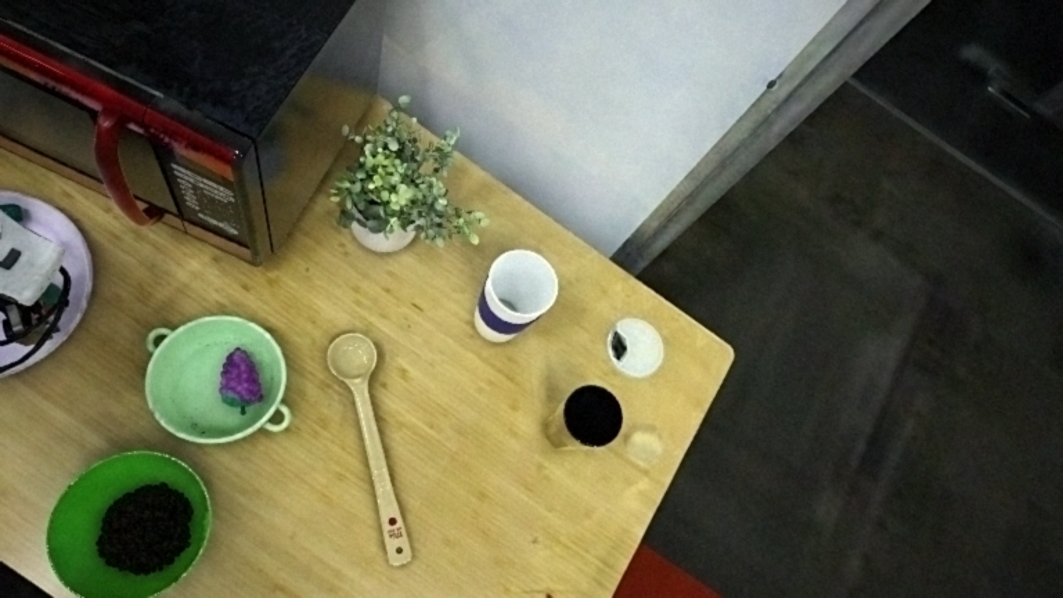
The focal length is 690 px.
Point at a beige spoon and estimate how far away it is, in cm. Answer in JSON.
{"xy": [353, 359], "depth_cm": 92.2}
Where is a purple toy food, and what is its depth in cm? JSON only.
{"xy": [235, 366], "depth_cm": 85.0}
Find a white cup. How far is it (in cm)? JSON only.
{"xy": [503, 312], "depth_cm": 84.6}
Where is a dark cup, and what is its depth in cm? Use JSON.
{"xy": [595, 417], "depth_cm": 91.6}
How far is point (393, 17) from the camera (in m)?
0.985
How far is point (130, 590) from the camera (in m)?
0.748
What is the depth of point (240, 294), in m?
0.918
